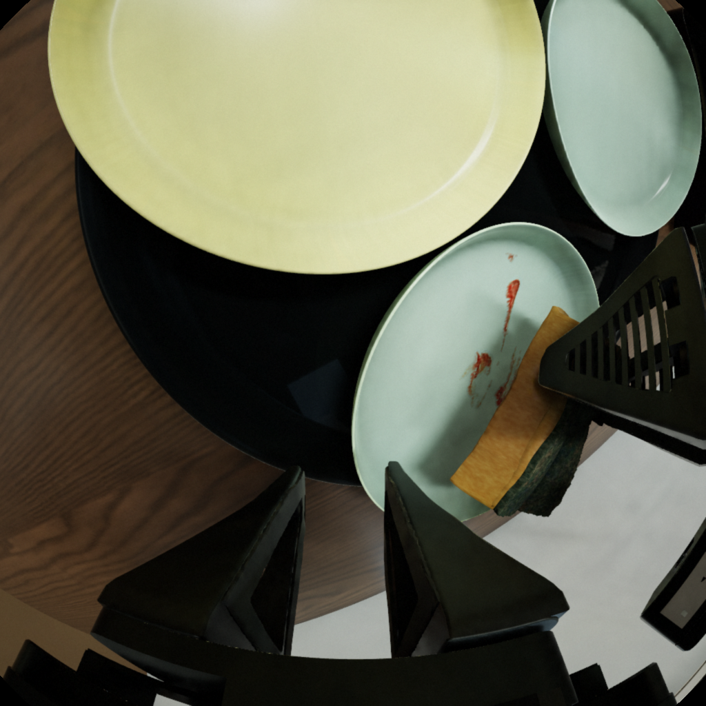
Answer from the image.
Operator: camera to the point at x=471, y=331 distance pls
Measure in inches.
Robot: 6.5 inches, roughly.
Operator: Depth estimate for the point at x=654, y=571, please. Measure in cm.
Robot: 22.1 centimetres.
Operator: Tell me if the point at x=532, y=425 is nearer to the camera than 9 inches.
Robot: Yes
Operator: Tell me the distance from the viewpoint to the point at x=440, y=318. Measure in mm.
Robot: I'd say 155 millimetres.
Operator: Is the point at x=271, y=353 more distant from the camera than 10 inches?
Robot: No
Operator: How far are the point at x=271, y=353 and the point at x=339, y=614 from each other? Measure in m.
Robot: Around 0.402 metres.
